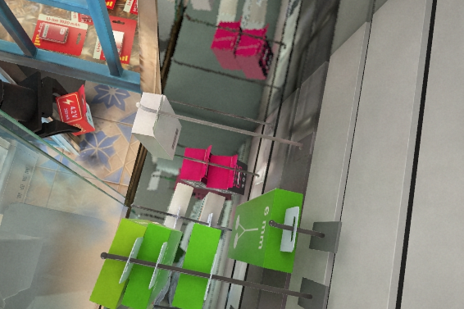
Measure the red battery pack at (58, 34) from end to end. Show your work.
Real span ≈ 10.9 cm
Edges: (35, 29), (84, 40)
Span in the image = √((84 - 35)² + (40 - 29)²) = 50 px
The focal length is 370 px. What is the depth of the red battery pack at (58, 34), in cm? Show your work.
Distance from the camera = focal length × real span / span in the image = 370 × 10.9 / 50 = 80.7 cm
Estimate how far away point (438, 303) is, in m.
0.208
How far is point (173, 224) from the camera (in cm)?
66.5
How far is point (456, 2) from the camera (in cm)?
26.0
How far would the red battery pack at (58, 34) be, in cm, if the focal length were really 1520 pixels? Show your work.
Distance from the camera = focal length × real span / span in the image = 1520 × 10.9 / 50 = 331.4 cm
